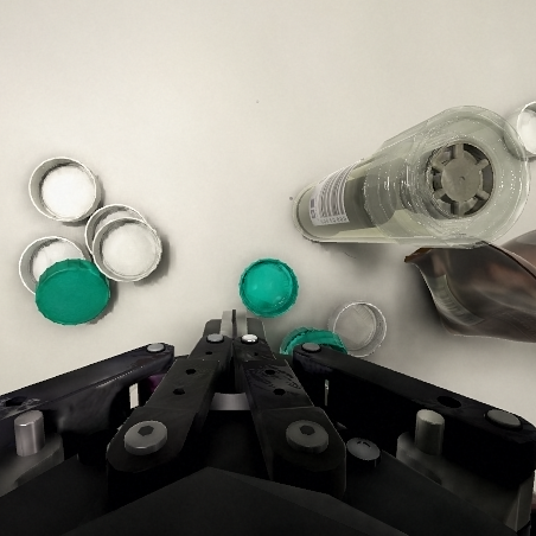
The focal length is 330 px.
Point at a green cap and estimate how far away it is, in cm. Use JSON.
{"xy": [278, 293], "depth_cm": 23.3}
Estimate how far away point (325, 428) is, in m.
0.054
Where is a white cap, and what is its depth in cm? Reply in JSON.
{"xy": [127, 236], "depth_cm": 20.6}
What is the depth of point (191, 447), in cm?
5.6
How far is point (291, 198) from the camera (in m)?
0.235
